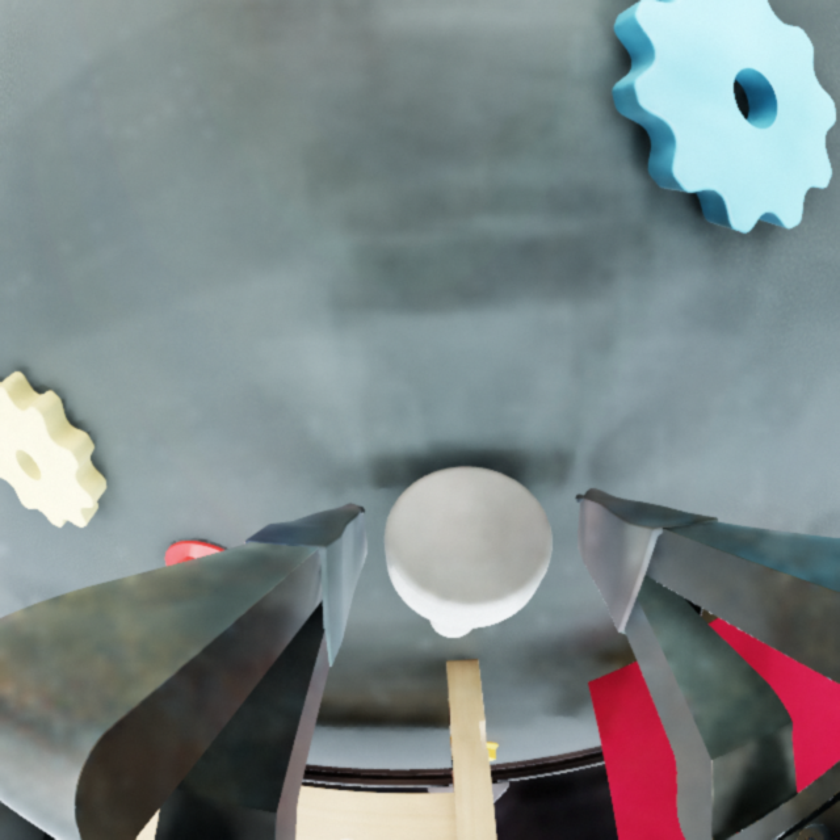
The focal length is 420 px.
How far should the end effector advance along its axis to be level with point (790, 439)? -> 0.8 centimeters
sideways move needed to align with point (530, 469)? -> Right: 1.5 centimeters
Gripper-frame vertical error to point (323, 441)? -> Up: 1.4 centimeters
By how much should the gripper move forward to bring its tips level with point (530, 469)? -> 0.9 centimeters
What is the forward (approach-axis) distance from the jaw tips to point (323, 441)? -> 0.7 centimeters
